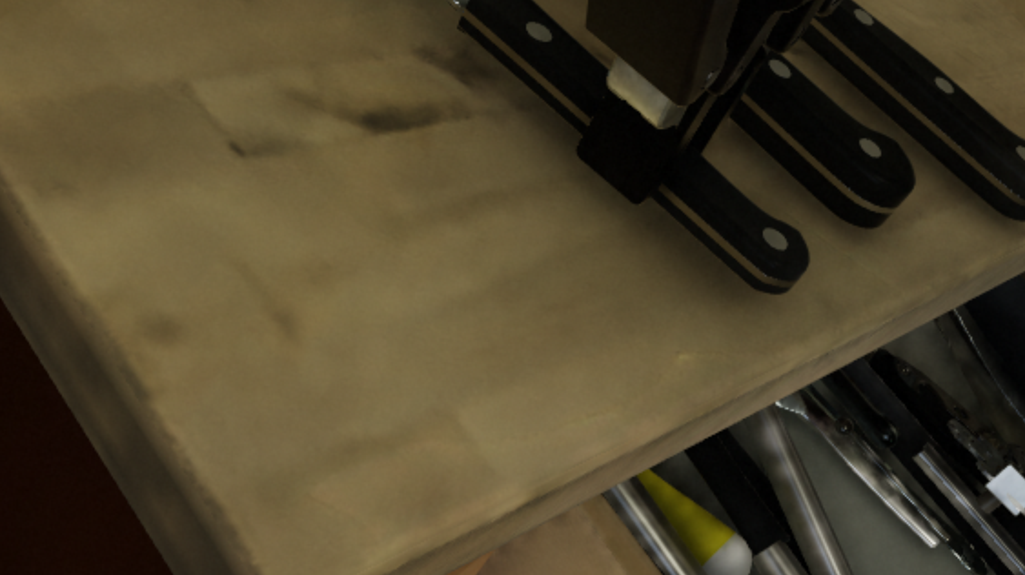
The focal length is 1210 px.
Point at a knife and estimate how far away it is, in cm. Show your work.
Pixel: (856, 195)
Edges: (797, 179), (846, 113)
Size in pixels = sqrt((846 - 797)**2 + (179 - 113)**2) = 82 px
True size ~ 2.3 cm
Depth = focal length * true size / size in pixels = 1210 * 2.3 / 82 = 33.9 cm
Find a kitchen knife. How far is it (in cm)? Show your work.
Pixel: (991, 168)
Edges: (910, 138), (955, 82)
Size in pixels = sqrt((955 - 910)**2 + (138 - 82)**2) = 72 px
True size ~ 2.3 cm
Depth = focal length * true size / size in pixels = 1210 * 2.3 / 72 = 38.7 cm
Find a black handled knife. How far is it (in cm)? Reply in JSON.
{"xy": [521, 35], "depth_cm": 29.3}
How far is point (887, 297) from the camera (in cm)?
33.0
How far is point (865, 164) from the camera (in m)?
0.33
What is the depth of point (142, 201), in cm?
23.3
